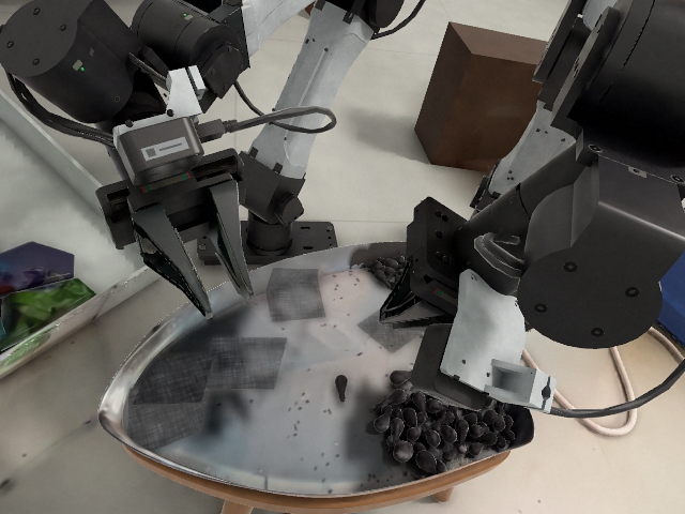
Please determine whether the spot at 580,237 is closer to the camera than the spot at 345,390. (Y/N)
Y
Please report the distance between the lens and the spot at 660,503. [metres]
about 0.58 m
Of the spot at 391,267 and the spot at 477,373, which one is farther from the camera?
the spot at 391,267
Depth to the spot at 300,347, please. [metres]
about 0.45 m
